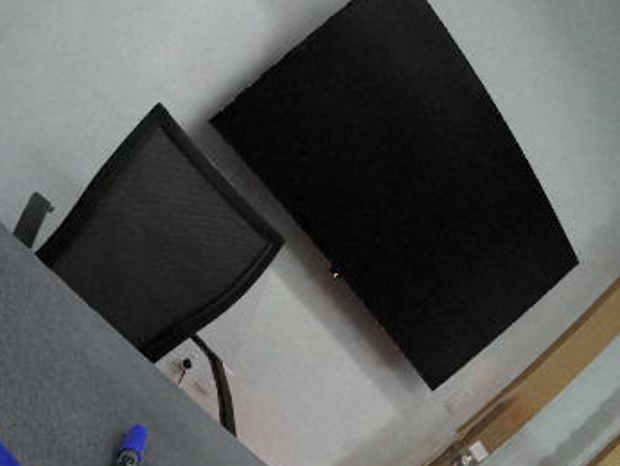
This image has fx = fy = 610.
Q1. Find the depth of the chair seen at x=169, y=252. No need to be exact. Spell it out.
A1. one hundred thirty-one centimetres

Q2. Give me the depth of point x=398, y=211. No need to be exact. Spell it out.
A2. one hundred eighty-eight centimetres

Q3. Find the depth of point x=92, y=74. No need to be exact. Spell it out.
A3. one hundred sixty-three centimetres

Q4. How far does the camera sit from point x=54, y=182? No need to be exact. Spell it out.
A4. one hundred sixty-seven centimetres

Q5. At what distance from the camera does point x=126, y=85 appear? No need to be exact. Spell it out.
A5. one hundred sixty-six centimetres

